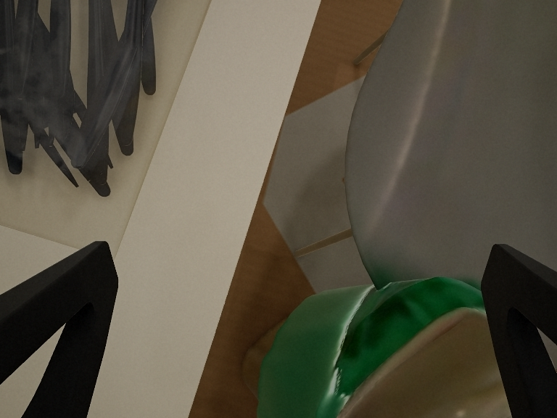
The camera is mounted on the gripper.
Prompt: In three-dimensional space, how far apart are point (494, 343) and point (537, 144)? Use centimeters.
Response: ~58.1 centimetres

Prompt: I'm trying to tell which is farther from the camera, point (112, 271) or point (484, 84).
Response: point (484, 84)

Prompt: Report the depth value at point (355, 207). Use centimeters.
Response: ~45.4 centimetres

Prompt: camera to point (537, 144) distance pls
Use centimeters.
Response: ~60.9 centimetres

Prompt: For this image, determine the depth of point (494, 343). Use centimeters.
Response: ~11.0 centimetres

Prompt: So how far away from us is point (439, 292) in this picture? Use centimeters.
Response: ~38.0 centimetres

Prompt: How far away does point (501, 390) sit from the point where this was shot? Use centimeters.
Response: ~31.3 centimetres

